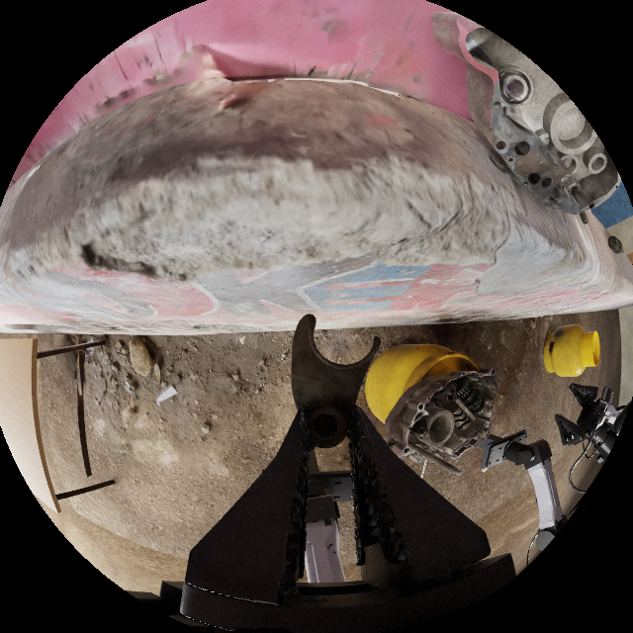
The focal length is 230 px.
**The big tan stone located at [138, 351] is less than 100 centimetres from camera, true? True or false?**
True.

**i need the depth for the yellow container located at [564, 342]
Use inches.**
25.7 inches or so.

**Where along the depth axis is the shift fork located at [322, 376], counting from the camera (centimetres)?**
I'd estimate 9.9 centimetres.

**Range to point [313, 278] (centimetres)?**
Roughly 19.9 centimetres from the viewpoint.

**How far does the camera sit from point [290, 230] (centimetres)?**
That's 13.4 centimetres.

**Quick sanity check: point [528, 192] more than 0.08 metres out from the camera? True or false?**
True.

